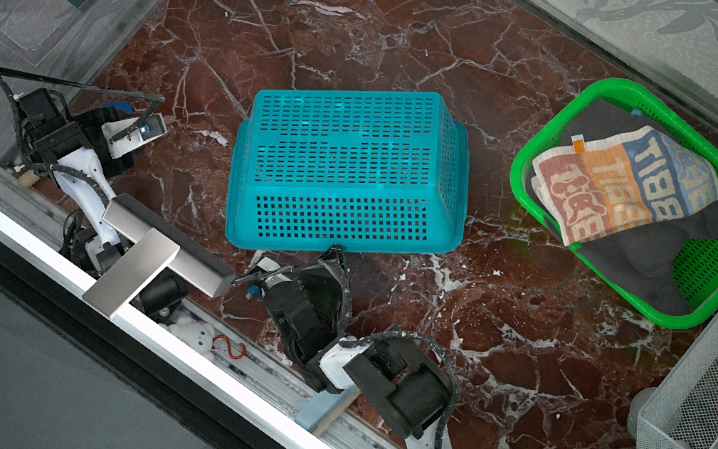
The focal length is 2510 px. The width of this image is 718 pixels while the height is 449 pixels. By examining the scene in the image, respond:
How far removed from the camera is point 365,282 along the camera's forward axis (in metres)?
3.79

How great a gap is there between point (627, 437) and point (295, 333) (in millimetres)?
537

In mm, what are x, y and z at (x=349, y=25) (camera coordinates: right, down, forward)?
(-16, -313, 3956)

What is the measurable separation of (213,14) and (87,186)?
605 mm

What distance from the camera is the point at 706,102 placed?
3913 millimetres

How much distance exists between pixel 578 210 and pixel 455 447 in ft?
1.29

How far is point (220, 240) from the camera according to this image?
382.2cm

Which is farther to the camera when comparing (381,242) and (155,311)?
(381,242)

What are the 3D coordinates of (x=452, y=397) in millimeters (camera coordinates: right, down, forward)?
(123, 227, 3293)

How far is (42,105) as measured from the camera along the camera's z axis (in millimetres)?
3566

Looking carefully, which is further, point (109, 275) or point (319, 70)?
point (319, 70)

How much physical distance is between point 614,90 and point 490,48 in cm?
23.4

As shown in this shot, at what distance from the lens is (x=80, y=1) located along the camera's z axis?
11.819 ft

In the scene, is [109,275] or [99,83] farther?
[99,83]

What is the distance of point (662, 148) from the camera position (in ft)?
12.21

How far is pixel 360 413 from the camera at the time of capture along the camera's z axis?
3.71 meters

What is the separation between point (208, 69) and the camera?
154.78 inches
